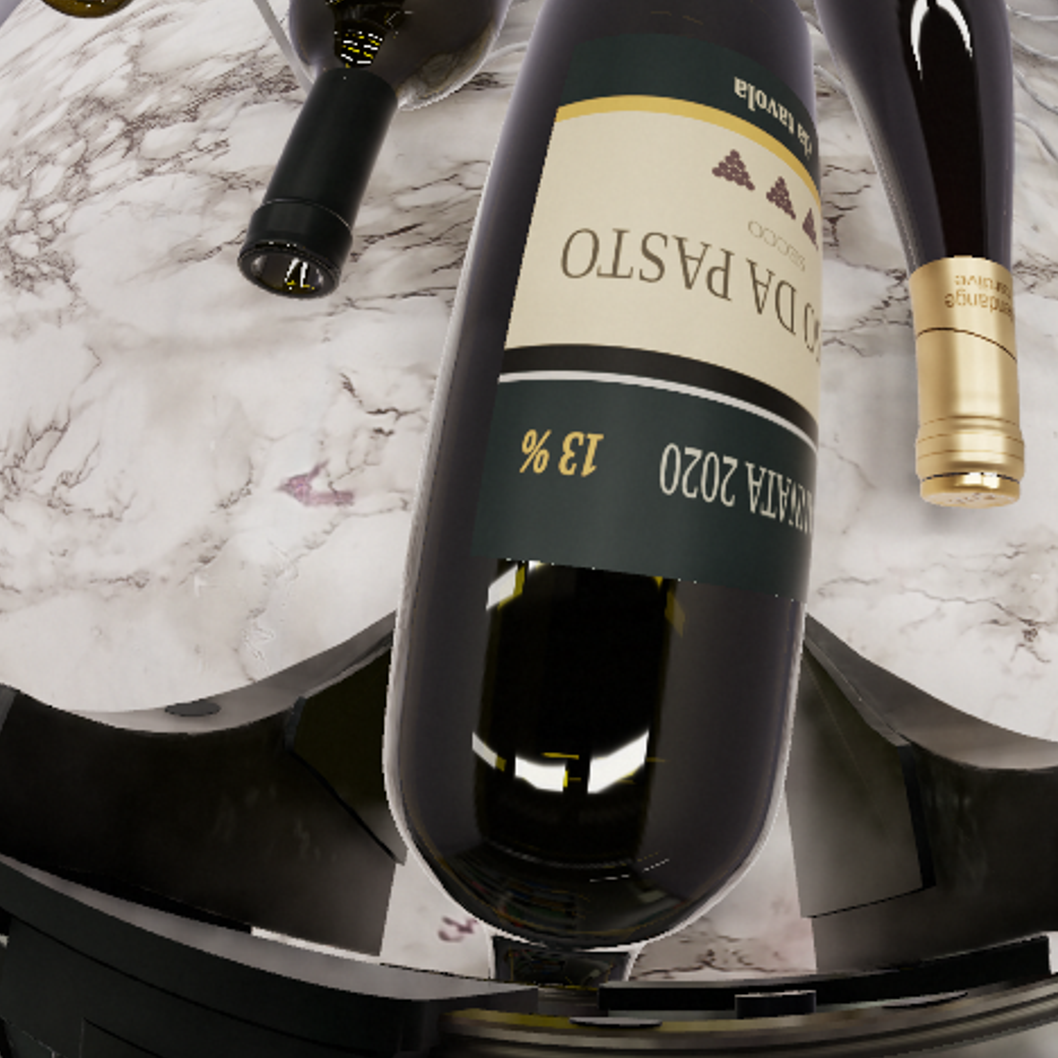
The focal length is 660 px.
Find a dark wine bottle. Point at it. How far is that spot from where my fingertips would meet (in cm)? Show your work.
Where the fingertips would meet: at (605, 582), depth ≈ 14.1 cm
Dark wine bottle: at (688, 91), depth ≈ 9.9 cm
Forward = object depth − fingertip depth = 9.9 − 14.1 = -4.2 cm
Right of the fingertips ≈ 1.5 cm
Down from the fingertips ≈ -9.0 cm
Total distance = √(forward² + right² + down²) = √((-4.2)² + 1.5² + (-9.0)²) = 10.0 cm
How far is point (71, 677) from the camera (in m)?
0.174
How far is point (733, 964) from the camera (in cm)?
15.8
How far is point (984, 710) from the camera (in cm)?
17.0
